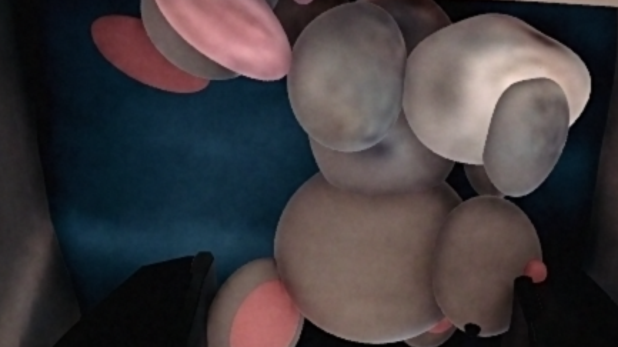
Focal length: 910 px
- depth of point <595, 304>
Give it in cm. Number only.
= 12.3
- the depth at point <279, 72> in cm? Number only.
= 12.4
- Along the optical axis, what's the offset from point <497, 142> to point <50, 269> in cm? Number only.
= 5.4
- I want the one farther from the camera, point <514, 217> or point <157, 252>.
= point <157, 252>
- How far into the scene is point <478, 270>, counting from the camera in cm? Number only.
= 12.9
